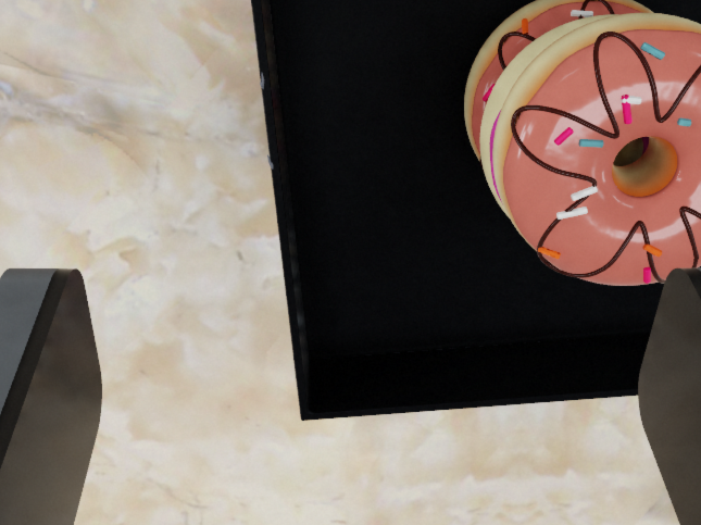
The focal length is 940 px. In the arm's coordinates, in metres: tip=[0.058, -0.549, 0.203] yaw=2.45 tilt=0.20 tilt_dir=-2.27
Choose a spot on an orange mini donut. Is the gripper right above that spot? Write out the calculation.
Orange mini donut: at (660, 223)
Where the gripper would land: (341, 26)
Offset right in the image ≈ 0.061 m
Offset up in the image ≈ -0.023 m
Image right, in the arm's axes = (cos(yaw), sin(yaw)) = (cos(2.45), sin(2.45)) = (-0.770, 0.638)
Image up, in the arm's axes = (-sin(yaw), cos(yaw)) = (-0.638, -0.770)
Move = offset right * image right + offset up * image up = 0.061 * (-0.770, 0.638) + (-0.023) * (-0.638, -0.770) = (-0.032, 0.057) m
Target = tip + move = (0.058, -0.549) + (-0.032, 0.057) = (0.026, -0.492) m
Length of the move = sqrt((-0.032)^2 + 0.057^2) = 0.065 m
Lined up (within 0.02 m)? 0.065 >= 0.02, so no
